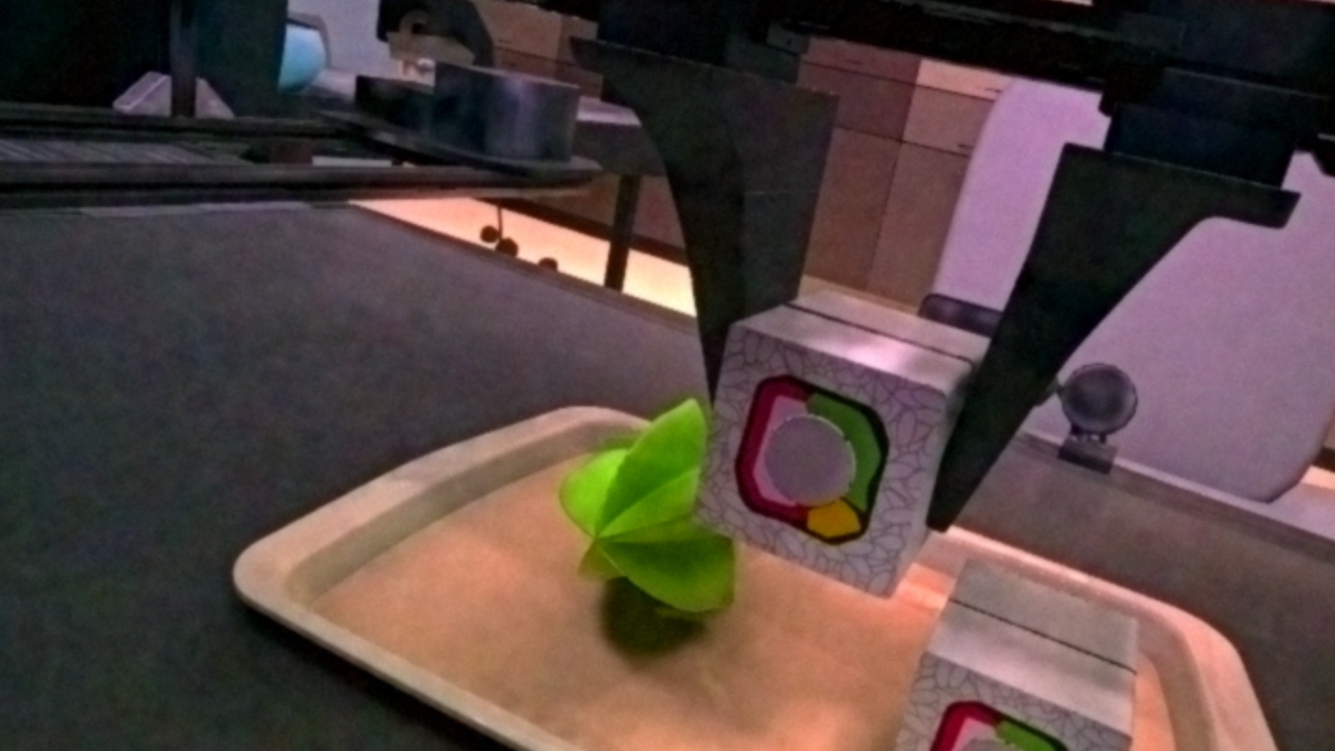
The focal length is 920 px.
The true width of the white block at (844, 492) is 1.5 inches.
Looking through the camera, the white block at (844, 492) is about 5.9 inches away.
